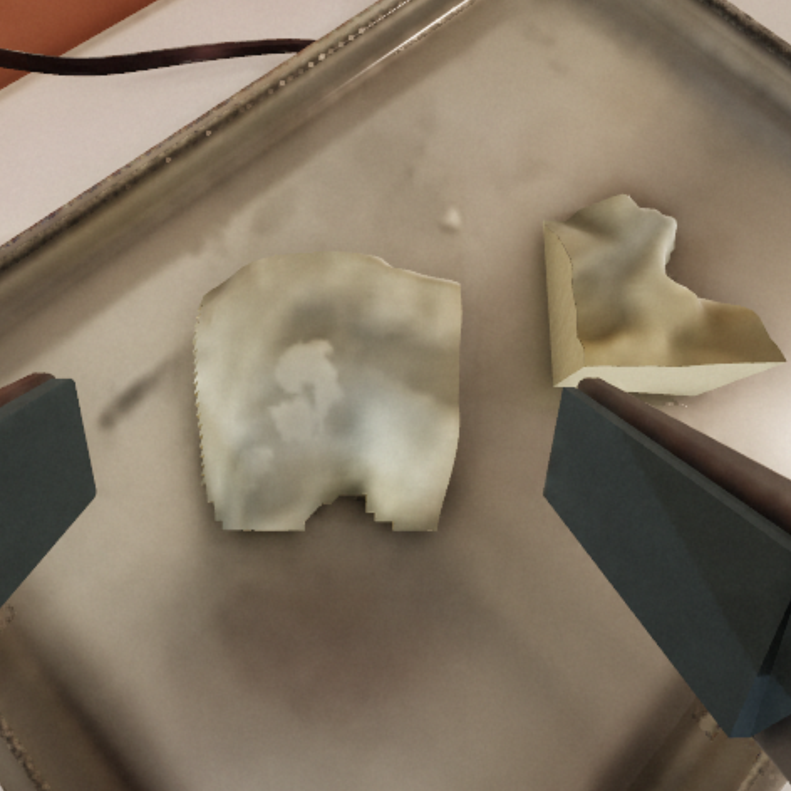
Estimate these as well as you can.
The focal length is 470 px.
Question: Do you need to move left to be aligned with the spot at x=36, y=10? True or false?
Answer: true

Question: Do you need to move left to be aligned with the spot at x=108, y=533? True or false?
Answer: true

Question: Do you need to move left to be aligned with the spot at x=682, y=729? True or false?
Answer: false

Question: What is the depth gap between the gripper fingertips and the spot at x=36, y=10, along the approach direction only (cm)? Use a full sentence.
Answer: The remaining forward travel before the fingers are even with the spot at x=36, y=10 is 30.8 cm.

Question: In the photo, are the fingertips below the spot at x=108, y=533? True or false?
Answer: False.

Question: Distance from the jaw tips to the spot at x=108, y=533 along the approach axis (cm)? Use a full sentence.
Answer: The remaining forward travel before the fingers are even with the spot at x=108, y=533 is 3.9 cm.

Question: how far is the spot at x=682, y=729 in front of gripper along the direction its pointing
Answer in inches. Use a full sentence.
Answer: To be level with the spot at x=682, y=729, the gripper must still advance 0.4 in.

